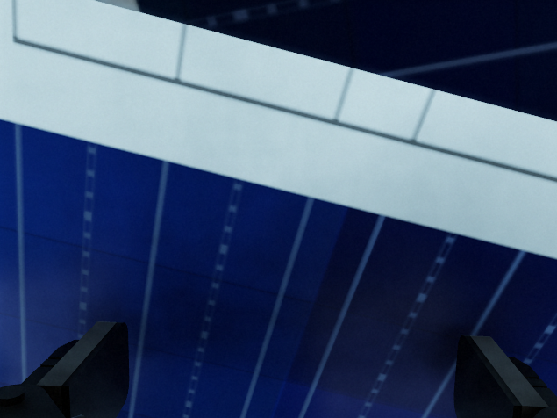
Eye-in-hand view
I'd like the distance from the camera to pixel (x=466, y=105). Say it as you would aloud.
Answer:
Twelve centimetres
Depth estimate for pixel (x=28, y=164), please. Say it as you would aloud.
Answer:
Fourteen centimetres
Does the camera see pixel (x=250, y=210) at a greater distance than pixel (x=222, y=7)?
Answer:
Yes
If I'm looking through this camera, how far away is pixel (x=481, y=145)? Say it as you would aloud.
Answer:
Twelve centimetres
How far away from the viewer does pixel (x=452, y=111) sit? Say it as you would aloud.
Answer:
Twelve centimetres
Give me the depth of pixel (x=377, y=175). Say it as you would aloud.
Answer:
Thirteen centimetres
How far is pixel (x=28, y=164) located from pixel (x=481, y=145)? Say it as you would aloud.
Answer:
Eleven centimetres
